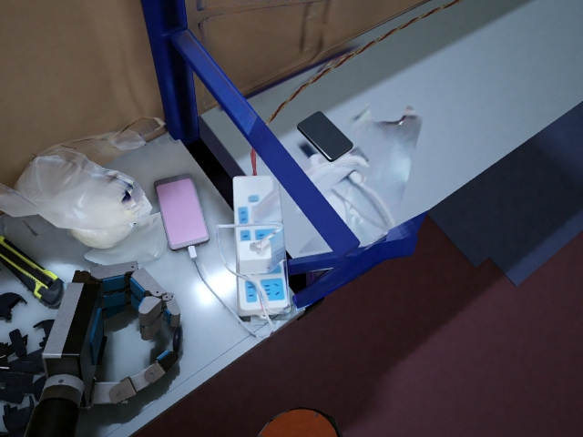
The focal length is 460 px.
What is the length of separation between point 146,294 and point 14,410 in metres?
0.238

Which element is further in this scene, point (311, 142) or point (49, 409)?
point (311, 142)

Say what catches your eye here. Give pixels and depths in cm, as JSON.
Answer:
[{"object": "black phone", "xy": [316, 128], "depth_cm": 85.5}, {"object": "white charger plug", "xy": [250, 266], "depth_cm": 66.7}, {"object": "white plastic bag", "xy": [71, 183], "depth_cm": 64.2}]

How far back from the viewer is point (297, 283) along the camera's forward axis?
765 millimetres

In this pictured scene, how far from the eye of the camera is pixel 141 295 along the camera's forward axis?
0.605 meters

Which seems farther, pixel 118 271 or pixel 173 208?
pixel 173 208

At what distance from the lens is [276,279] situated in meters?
0.704

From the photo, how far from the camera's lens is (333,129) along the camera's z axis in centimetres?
85.9

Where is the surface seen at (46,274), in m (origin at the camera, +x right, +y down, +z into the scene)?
(-0.363, 0.083, 0.684)

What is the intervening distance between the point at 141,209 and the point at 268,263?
20.9 centimetres

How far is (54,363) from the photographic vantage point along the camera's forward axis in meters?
0.496

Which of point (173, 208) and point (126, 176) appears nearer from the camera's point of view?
point (126, 176)

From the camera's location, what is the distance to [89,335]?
1.776ft

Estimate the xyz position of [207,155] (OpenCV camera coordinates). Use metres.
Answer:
(-0.156, -0.117, 0.854)

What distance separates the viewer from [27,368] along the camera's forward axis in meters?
0.632

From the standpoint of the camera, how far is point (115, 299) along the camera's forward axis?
628 mm

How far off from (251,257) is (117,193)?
212mm

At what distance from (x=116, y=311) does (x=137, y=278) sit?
87 mm
